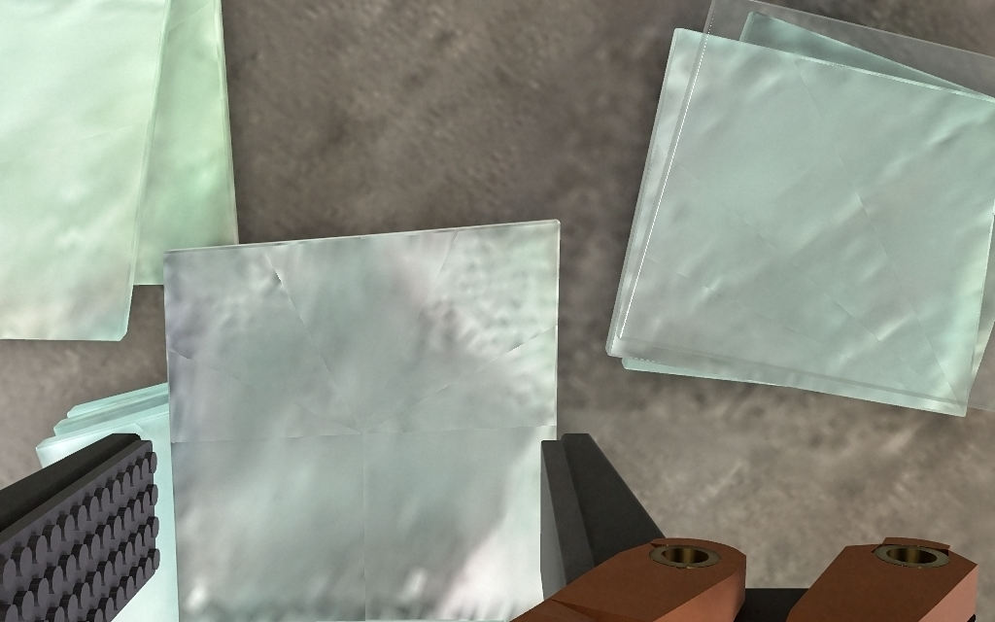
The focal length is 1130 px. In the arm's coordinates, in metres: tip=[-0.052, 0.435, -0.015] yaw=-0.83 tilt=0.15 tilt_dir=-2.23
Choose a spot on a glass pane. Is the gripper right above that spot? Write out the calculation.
Glass pane: pixel (183, 165)
Going straight down, the gripper lands at: (363, 461)
Gap right in the image ~ -0.032 m
Gap up in the image ~ 0.047 m
Image right, in the arm's axes = (cos(yaw), sin(yaw)) = (cos(-0.83), sin(-0.83)) = (0.675, -0.738)
Image up, in the arm's axes = (-sin(yaw), cos(yaw)) = (0.738, 0.675)
Move = gap right * image right + gap up * image up = -0.032 * (0.675, -0.738) + 0.047 * (0.738, 0.675) = (0.013, 0.055) m
Target = tip + move = (-0.052, 0.435) + (0.013, 0.055) = (-0.039, 0.490) m
Distance to move = sqrt(0.013**2 + 0.055**2) = 0.057 m
Lined up (within 0.02 m)? 0.057 >= 0.02, so no
